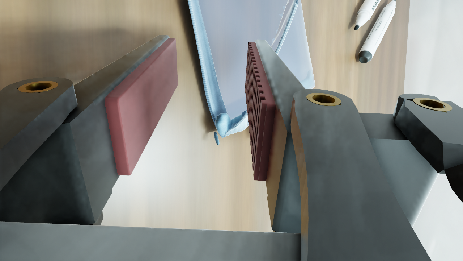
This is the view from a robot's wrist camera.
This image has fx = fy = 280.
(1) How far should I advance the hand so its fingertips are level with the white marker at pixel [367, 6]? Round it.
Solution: about 23cm
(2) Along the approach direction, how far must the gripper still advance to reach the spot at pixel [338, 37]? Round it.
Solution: about 19cm
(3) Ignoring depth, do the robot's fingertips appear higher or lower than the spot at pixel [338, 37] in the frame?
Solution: lower
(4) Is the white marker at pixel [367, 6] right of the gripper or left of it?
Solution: right
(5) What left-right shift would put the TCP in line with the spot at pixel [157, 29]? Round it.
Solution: left by 3cm
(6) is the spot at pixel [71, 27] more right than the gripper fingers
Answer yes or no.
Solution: no
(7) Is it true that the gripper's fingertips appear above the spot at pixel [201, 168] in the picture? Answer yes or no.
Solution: yes
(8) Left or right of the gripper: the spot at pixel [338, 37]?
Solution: right
